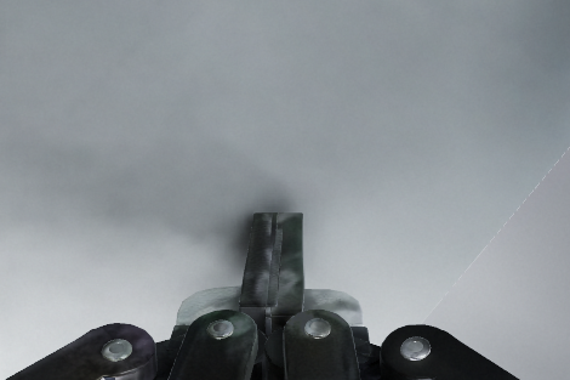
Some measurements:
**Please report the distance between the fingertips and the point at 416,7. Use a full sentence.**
From the end effector fingertips to the point at 416,7 it is 64 mm.

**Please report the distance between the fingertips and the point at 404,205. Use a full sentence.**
From the end effector fingertips to the point at 404,205 it is 33 mm.

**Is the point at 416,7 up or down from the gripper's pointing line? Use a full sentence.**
For pointing at the point at 416,7, the required vertical shift in gripper coordinates is up.

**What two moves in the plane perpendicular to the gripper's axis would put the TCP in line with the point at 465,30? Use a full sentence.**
To line the gripper up with the point at 465,30 in its own frame, it should move 43 mm right and 48 mm up.

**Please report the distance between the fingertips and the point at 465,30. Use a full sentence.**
From the end effector fingertips to the point at 465,30 it is 66 mm.

